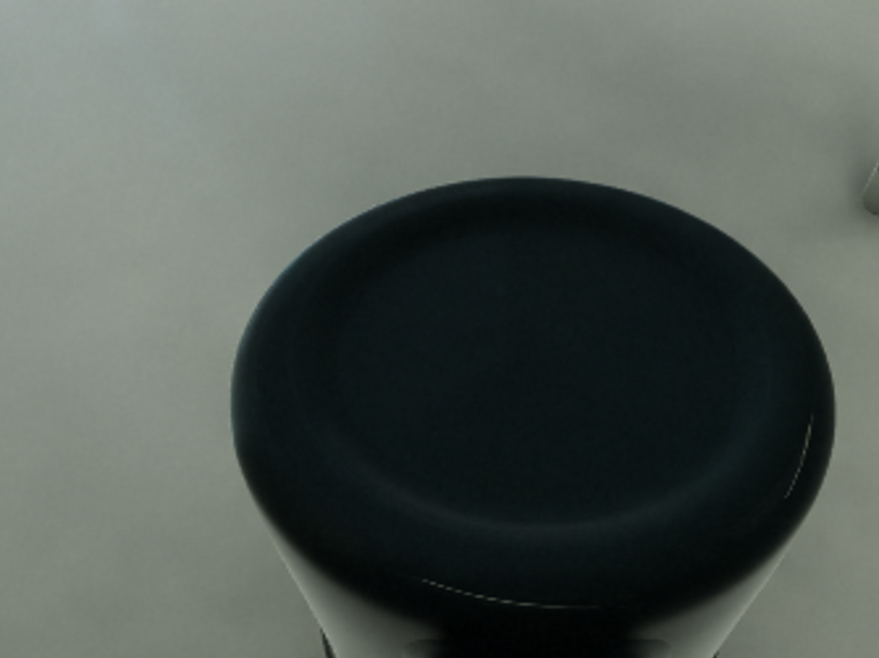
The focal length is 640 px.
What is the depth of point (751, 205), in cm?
26.6
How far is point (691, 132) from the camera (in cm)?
29.3
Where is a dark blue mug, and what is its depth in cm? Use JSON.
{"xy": [552, 491], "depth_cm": 8.4}
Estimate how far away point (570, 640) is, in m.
0.074
